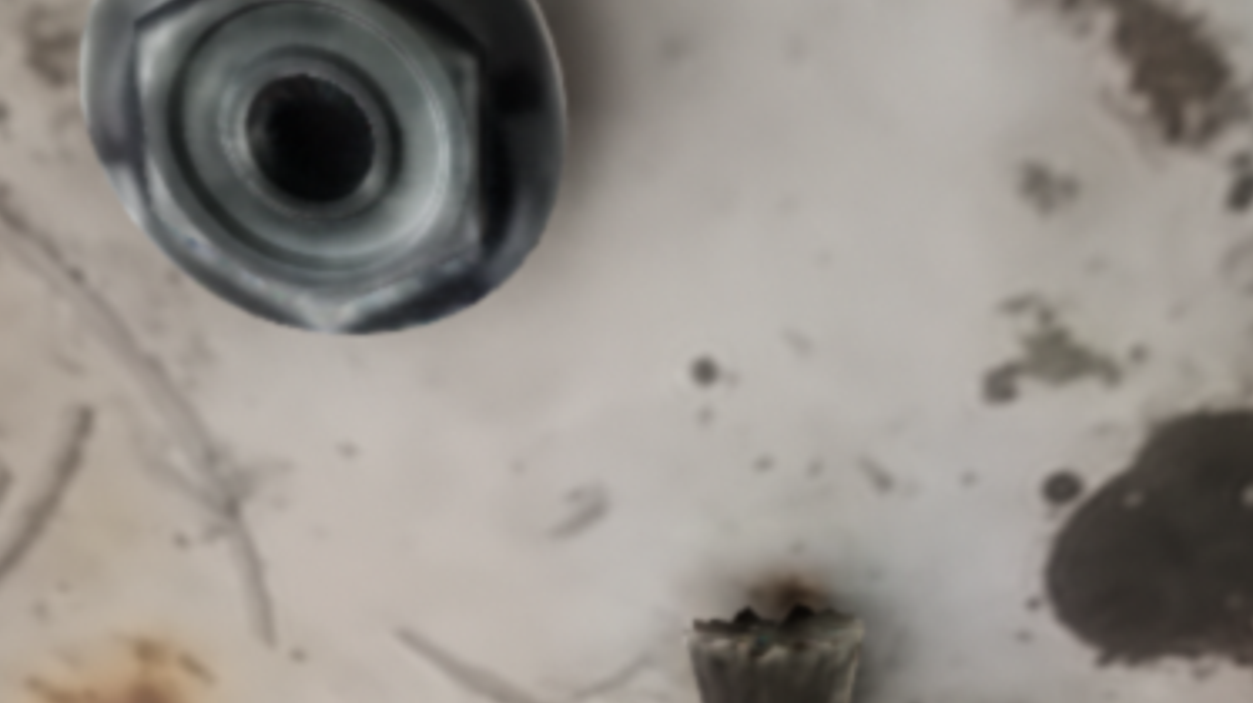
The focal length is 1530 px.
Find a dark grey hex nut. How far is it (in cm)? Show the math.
Position in the image: (249, 155)
Opposite edges: (87, 132), (566, 132)
Size in pixels = 566 - 87 = 479 px
Real size ≈ 3.6 cm
Depth = focal length · real size / size in pixels = 1530 · 3.6 / 479 = 11.5 cm
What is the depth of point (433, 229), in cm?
11.3
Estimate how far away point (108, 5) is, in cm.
11.0
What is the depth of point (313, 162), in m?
0.12
